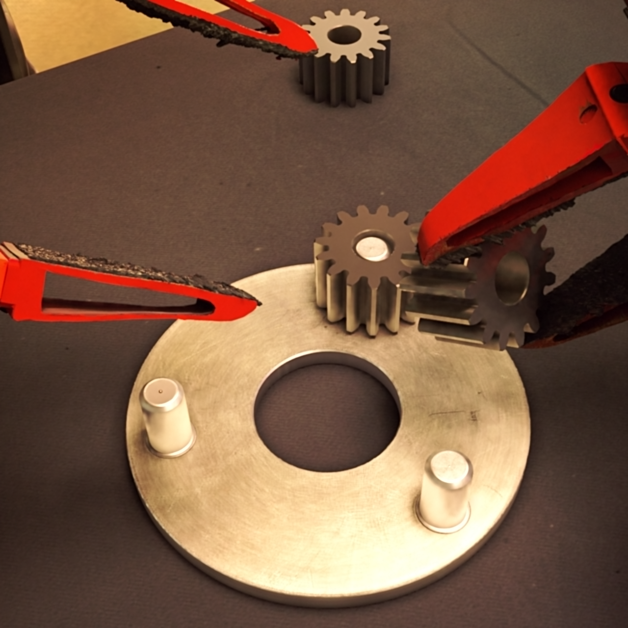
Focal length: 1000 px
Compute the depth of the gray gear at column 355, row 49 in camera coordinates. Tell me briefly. Approximately 450 mm.
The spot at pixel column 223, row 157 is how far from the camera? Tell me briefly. Roughly 442 mm.
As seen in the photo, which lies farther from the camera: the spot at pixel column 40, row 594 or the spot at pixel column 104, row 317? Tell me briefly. The spot at pixel column 40, row 594, I'd say.
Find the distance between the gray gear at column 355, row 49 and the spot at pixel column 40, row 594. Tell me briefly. Straight line: 269 mm.
